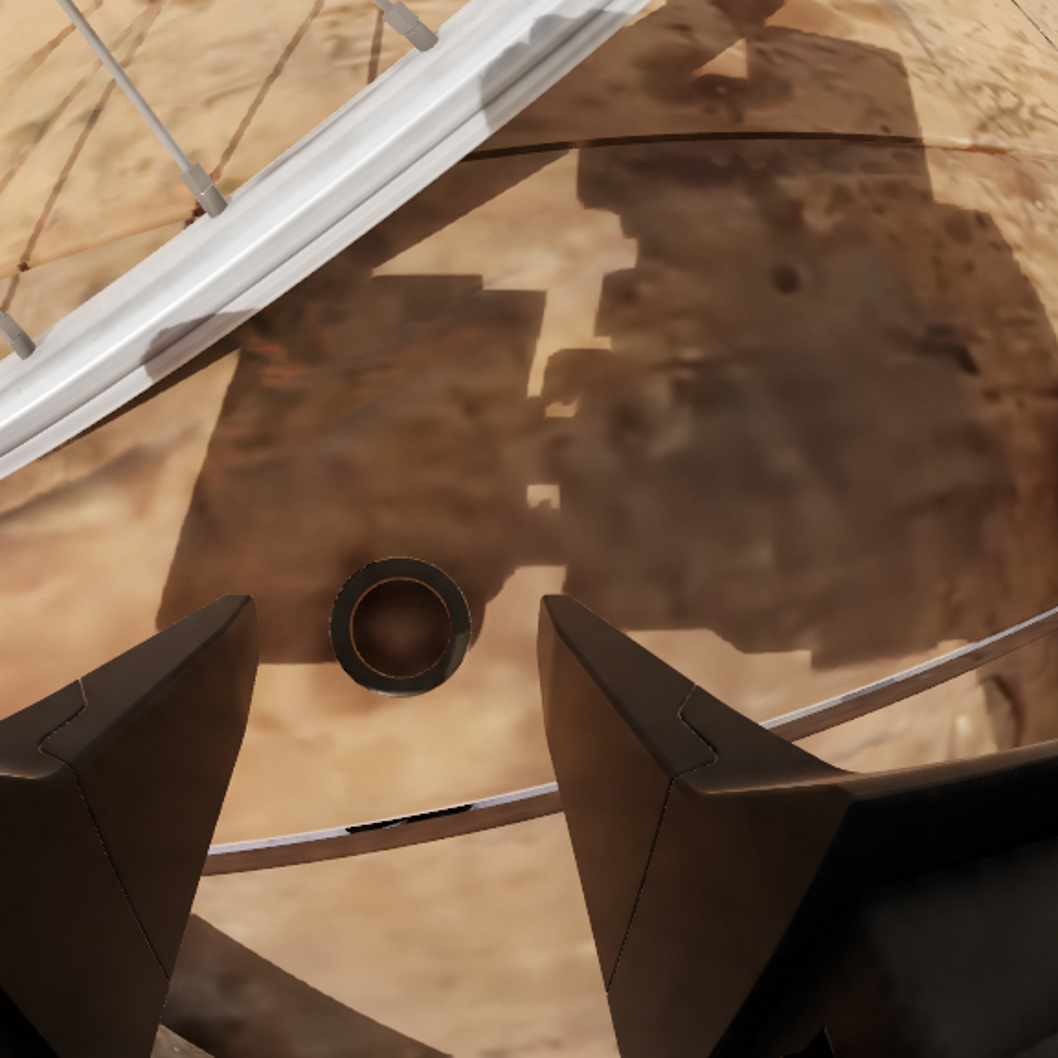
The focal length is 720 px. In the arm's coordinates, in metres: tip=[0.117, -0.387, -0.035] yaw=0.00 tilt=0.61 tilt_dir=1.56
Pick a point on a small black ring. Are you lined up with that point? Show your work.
Small black ring: pixel (351, 594)
Where the gripper would land if it went straight down: (405, 635)
Gap right in the image ≈ -0.009 m
Gap up in the image ≈ 0.008 m
Image right, in the arm's axes = (cos(yaw), sin(yaw)) = (cos(0.00), sin(0.00)) = (1.000, 0.000)
Image up, in the arm's axes = (-sin(yaw), cos(yaw)) = (0.000, 1.000)
Move = gap right × image right + gap up × image up = -0.009 × (1.000, 0.000) + 0.008 × (0.000, 1.000) = (-0.009, 0.008) m
Goal = tip + move = (0.117, -0.387) + (-0.009, 0.008) = (0.108, -0.379) m
Distance to move = √((-0.009)² + 0.008²) = 0.012 m
Lined up (within 0.02 m)? 0.012 < 0.02, so yes
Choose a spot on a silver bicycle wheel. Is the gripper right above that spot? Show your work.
Silver bicycle wheel: pixel (485, 50)
Where the gripper would land if it went straight down: (405, 635)
Gap right in the image ≈ 0.014 m
Gap up in the image ≈ 0.088 m
Image right, in the arm's axes = (cos(yaw), sin(yaw)) = (cos(0.00), sin(0.00)) = (1.000, 0.000)
Image up, in the arm's axes = (-sin(yaw), cos(yaw)) = (0.000, 1.000)
Move = gap right × image right + gap up × image up = 0.014 × (1.000, 0.000) + 0.088 × (0.000, 1.000) = (0.014, 0.088) m
Goal = tip + move = (0.117, -0.387) + (0.014, 0.088) = (0.131, -0.299) m
Distance to move = √(0.014² + 0.088²) = 0.089 m
Lined up (within 0.02 m)? 0.089 ≥ 0.02, so no
